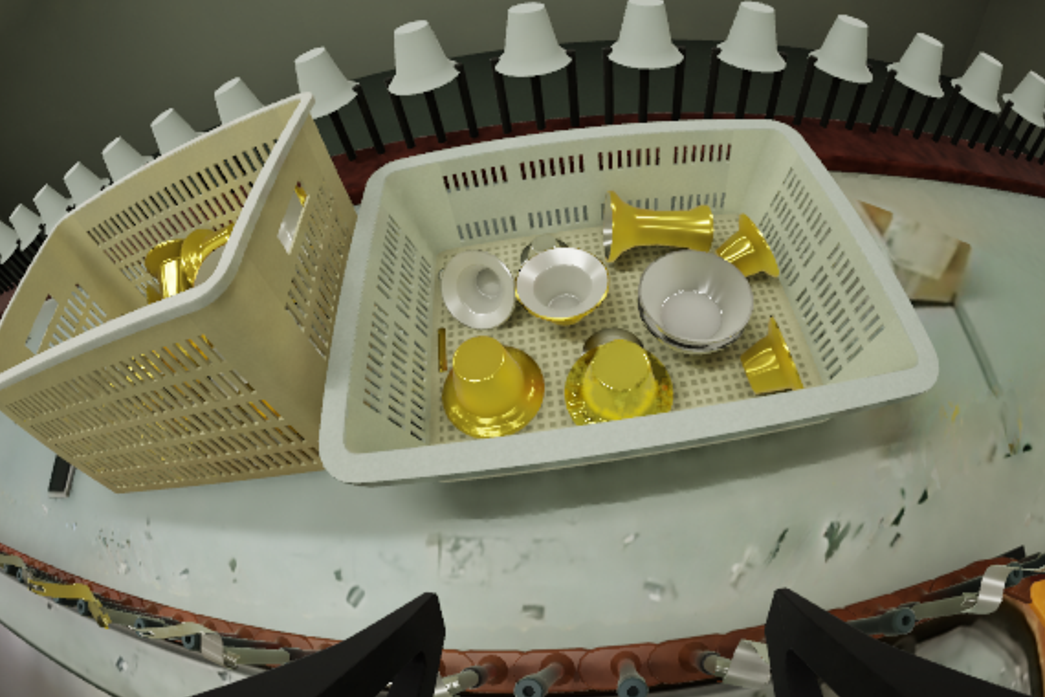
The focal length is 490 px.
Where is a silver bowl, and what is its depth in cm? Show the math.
Position in the image: (715, 296)
Edges: (638, 297), (753, 297)
Span in pixels = 753 − 638 = 115 px
True span ≈ 11.5 cm
Distance from the camera = focal length × true span ÷ span in pixels = 490 × 11.5 ÷ 115 = 49.0 cm
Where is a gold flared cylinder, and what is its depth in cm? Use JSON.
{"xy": [616, 228], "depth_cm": 49.1}
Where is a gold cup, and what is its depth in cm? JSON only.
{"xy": [501, 402], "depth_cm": 43.9}
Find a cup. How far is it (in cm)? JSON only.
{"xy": [549, 277], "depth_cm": 51.1}
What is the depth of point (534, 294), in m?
0.487
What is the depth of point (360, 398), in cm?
36.0
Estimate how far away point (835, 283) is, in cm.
43.5
